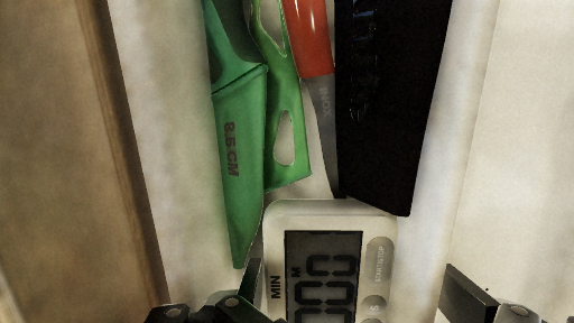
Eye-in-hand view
### What is the depth value of the black sheath located at (x=373, y=100)? Measure in centimetres.
11.1 cm.

### distance from camera to the green utensil located at (x=237, y=105)? Measure in centimetres.
12.2 cm.

### Quick one: depth of the surface at (x=537, y=58)? Measure in centimetres.
11.7 cm.

### Depth to the red handled paring knife located at (x=322, y=79), please. Measure in centimetres.
12.1 cm.

### Not the pixel distance, the real one: how far is the black sheath located at (x=373, y=100) from the green utensil located at (x=237, y=105)? Measure in centimetres.
5.4 cm.

